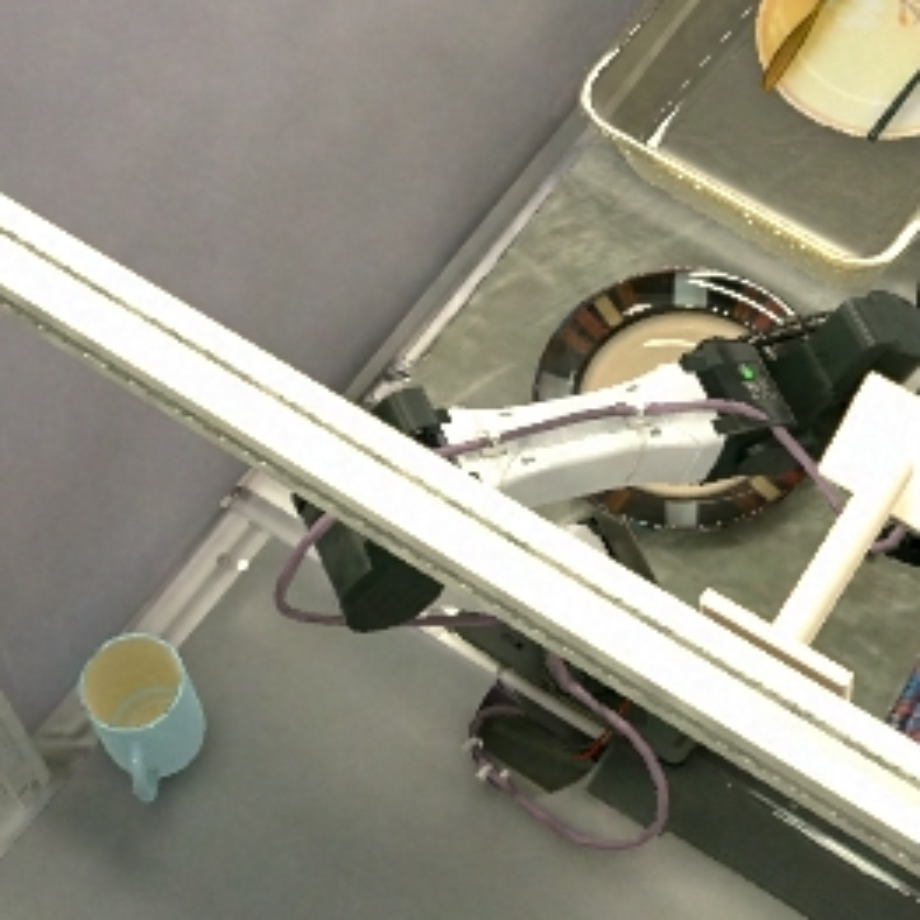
Give the true size of the light blue mug at (138, 683) along its longest axis. Use metres. A rough figure will do. Digits only.

0.1

Please tell me the depth of the cream plate at (914, 19) as seen from the camera. Use metres. A rough figure will do. Digits only.

2.2

Distance of the plastic bin at (701, 75) from the lens? Use metres. A rough figure will do. Digits only.

2.2

